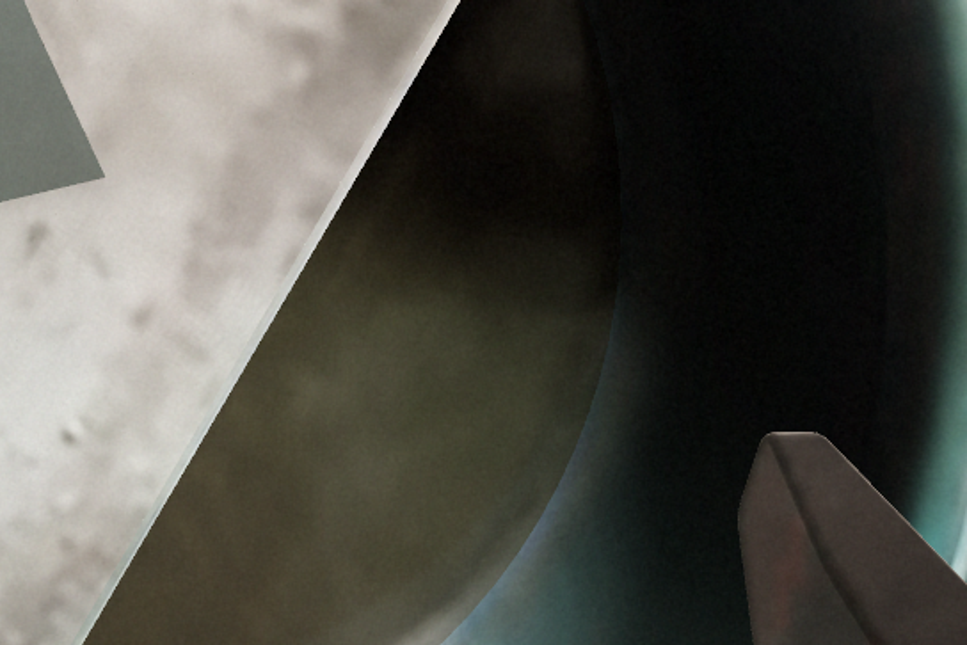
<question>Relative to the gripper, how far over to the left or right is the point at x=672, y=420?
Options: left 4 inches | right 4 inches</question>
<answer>right 4 inches</answer>
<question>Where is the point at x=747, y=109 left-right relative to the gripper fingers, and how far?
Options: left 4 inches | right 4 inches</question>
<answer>right 4 inches</answer>
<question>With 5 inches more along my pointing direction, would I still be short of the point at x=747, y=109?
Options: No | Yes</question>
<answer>Yes</answer>
